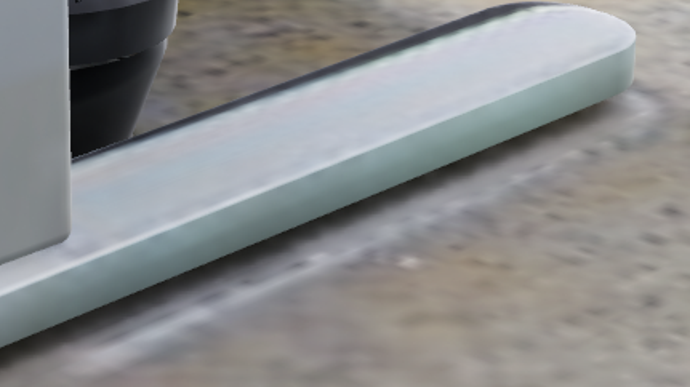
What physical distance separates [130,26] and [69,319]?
0.509 ft

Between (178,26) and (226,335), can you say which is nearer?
(226,335)

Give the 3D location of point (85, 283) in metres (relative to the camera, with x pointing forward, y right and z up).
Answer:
(1.049, -0.089, -0.031)

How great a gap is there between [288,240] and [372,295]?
0.06 metres

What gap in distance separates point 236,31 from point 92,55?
0.20m

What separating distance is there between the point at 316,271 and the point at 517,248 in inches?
3.06

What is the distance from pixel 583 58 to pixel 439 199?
0.10m

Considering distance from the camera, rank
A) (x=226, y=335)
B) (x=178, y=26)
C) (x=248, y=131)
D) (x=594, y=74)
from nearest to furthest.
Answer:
1. (x=226, y=335)
2. (x=248, y=131)
3. (x=594, y=74)
4. (x=178, y=26)

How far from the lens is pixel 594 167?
3.959 feet

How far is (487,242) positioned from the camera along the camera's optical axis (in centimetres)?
113.8

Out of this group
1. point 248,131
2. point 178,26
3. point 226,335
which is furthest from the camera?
point 178,26

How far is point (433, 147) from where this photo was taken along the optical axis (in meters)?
1.17

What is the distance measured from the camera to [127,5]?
1.16m

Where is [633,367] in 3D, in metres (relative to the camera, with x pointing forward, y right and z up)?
(1.044, 0.098, -0.059)

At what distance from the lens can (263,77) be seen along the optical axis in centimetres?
129.1

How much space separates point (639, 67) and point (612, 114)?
57mm

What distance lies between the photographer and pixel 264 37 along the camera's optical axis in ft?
4.38

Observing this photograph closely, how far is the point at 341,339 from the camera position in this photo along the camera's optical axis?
1059 millimetres

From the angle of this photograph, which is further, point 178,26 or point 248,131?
point 178,26

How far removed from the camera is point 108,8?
1147 millimetres

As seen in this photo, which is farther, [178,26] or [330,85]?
[178,26]

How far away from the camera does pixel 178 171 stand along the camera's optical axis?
3.649ft

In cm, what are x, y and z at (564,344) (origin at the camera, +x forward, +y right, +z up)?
(105.9, 7.6, -5.2)
